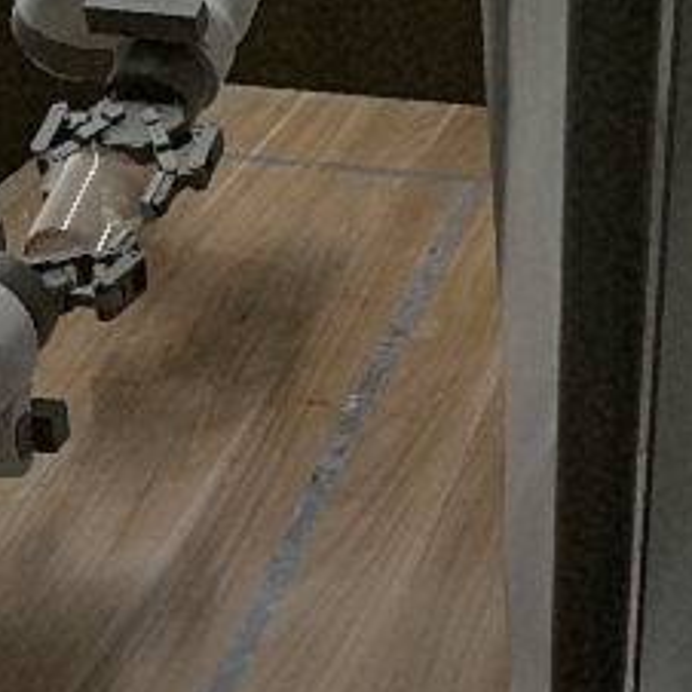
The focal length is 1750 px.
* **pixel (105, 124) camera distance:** 1.38 m
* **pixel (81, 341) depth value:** 1.50 m
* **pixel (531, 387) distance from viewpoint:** 0.51 m
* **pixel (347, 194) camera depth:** 1.78 m
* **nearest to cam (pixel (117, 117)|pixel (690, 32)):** pixel (690, 32)
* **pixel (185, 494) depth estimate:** 1.27 m
